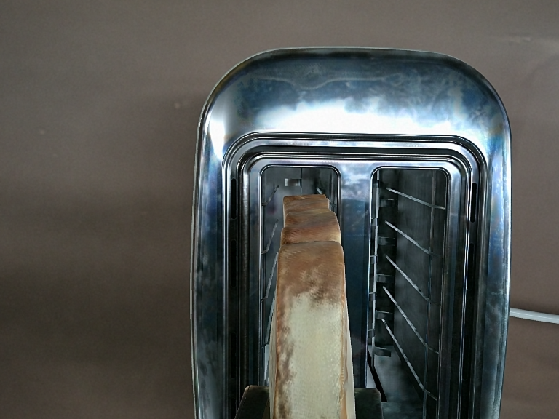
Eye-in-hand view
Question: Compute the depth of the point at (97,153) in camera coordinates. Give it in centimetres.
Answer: 44.7 cm.

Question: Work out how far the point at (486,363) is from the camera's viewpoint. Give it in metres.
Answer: 0.271 m.

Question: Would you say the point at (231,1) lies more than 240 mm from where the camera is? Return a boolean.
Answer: True

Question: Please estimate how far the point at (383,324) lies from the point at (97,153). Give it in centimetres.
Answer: 25.8 cm.

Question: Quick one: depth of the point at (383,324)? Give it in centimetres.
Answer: 42.4 cm.

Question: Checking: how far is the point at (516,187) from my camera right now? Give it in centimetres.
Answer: 44.3 cm.

